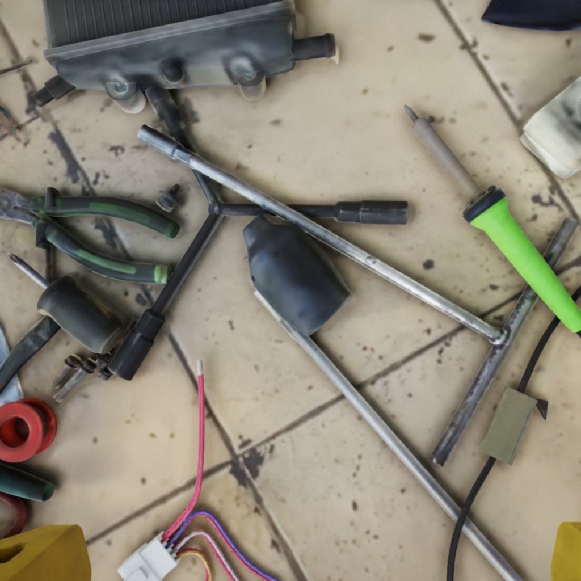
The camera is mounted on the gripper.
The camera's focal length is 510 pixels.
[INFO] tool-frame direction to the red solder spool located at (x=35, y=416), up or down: down
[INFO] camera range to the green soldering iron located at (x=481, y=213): 34.1 centimeters
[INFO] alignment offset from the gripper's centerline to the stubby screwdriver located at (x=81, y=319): 15.4 centimeters left; 6.6 centimeters down
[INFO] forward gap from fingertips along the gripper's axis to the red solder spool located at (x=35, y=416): 22.4 centimeters
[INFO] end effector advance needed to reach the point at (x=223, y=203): 29.4 centimeters
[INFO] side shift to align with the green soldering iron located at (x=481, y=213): 11.6 centimeters right
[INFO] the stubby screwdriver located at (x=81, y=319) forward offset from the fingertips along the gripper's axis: 24.4 centimeters
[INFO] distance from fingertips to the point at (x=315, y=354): 26.5 centimeters
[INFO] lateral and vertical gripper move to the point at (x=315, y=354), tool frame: 0.6 centimeters right; 9.3 centimeters down
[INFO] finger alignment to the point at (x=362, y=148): 3.9 centimeters right; 3.9 centimeters up
